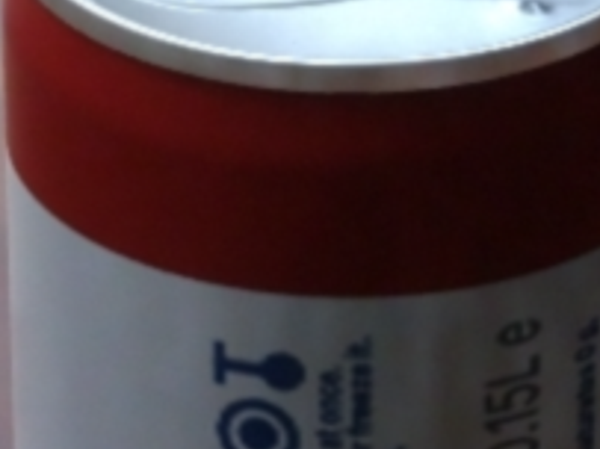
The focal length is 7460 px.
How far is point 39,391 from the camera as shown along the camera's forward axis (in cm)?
56.4

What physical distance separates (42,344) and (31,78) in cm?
2.2

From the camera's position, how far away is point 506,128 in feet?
1.77

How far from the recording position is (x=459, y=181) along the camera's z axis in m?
0.54

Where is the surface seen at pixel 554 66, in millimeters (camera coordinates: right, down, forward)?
(18, -11, 540)

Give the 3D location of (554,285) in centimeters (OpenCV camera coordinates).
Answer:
(1.9, 0.4, 54.7)

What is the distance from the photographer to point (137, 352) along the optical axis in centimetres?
55.1

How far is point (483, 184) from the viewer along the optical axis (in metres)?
0.54

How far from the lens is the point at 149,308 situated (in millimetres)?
548

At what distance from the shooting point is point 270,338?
1.788ft

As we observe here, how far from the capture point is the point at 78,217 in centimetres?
55.0

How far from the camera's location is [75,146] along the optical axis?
54.7 centimetres

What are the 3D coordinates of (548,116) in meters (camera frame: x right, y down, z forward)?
(0.018, -0.008, 0.540)
